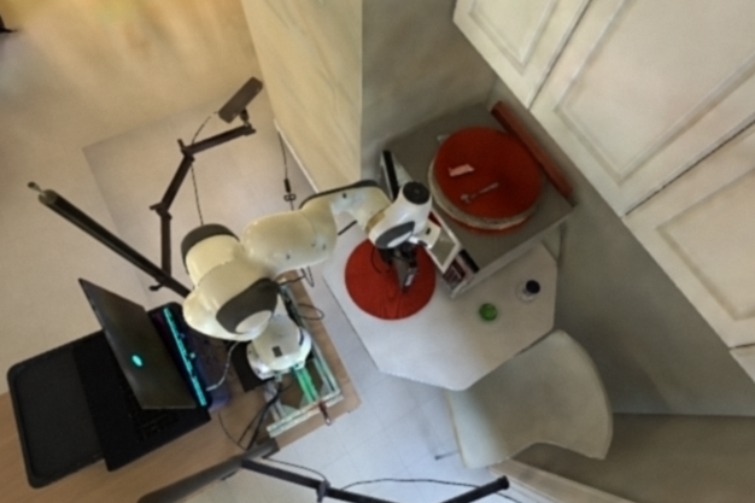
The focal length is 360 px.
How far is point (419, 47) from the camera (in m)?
1.004
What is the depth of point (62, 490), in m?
1.140
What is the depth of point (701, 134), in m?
0.592
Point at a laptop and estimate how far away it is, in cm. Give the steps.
Pixel: (133, 417)
Endpoints: (116, 294), (162, 446)
Size in pixels = √((162 - 116)² + (446 - 294)²) = 159 px
Actual size ≈ 43.7 cm
Distance from the camera = focal length × actual size / size in pixels = 360 × 43.7 / 159 = 98.9 cm
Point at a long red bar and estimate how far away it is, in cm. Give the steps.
Pixel: (556, 176)
Endpoints: (494, 104), (570, 192)
Size in pixels = √((570 - 494)² + (192 - 104)²) = 116 px
Actual size ≈ 43.6 cm
Distance from the camera = focal length × actual size / size in pixels = 360 × 43.6 / 116 = 135.3 cm
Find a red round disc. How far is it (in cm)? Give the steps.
Pixel: (492, 156)
Endpoints: (435, 172), (540, 172)
Size in pixels = 540 - 435 = 105 px
Actual size ≈ 37.9 cm
Distance from the camera = focal length × actual size / size in pixels = 360 × 37.9 / 105 = 129.9 cm
